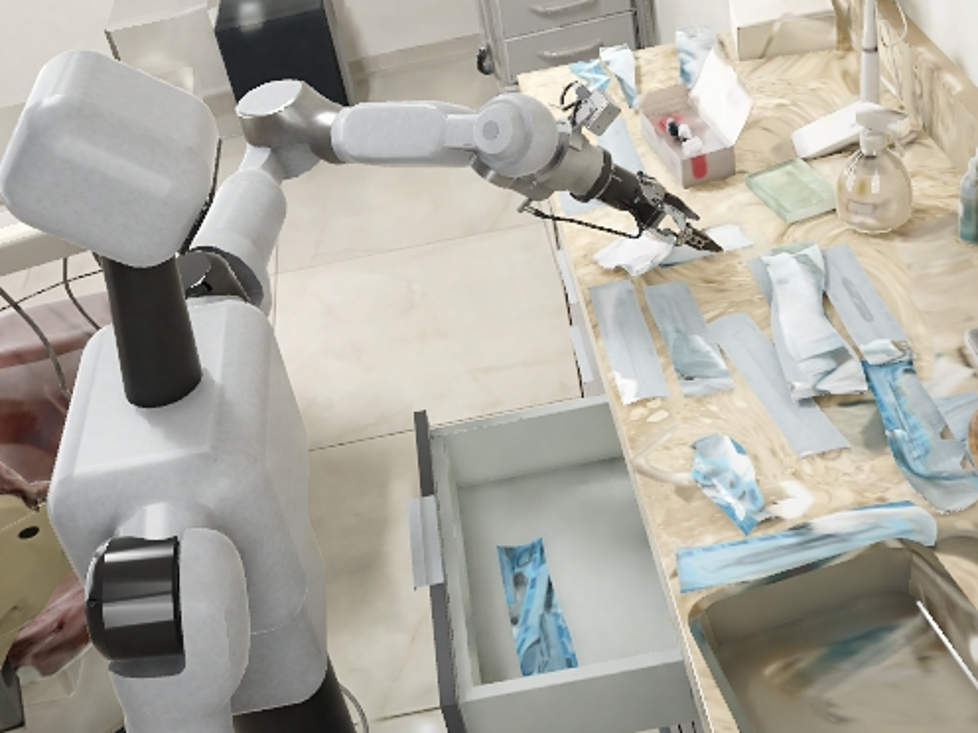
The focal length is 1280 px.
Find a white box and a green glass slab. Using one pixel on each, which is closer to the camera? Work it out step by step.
White box: at (768, 20), depth: about 195.6 cm
Green glass slab: at (789, 178), depth: about 166.4 cm
Comparison: 166.4 < 195.6
Answer: green glass slab
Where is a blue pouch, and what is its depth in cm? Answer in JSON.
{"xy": [545, 625], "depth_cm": 159.1}
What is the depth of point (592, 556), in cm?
167.4
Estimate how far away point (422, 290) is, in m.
3.34
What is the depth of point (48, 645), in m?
2.05
